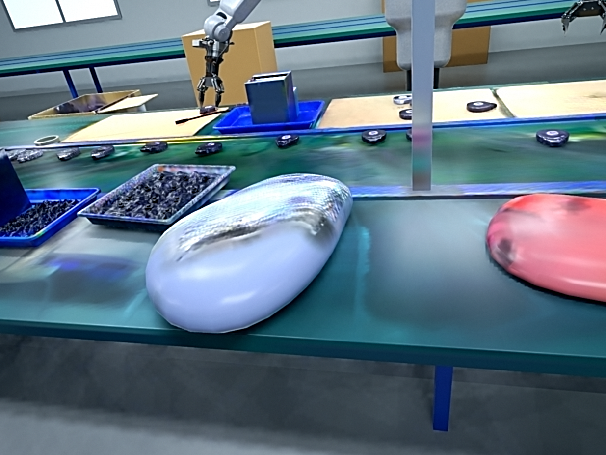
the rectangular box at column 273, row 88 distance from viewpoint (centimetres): 130
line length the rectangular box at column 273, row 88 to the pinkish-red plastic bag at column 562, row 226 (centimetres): 92
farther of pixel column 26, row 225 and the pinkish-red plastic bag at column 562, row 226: pixel column 26, row 225
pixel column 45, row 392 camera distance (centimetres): 151
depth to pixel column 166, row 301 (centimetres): 55
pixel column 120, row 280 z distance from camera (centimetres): 73
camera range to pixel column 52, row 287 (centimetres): 74
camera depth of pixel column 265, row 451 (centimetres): 122
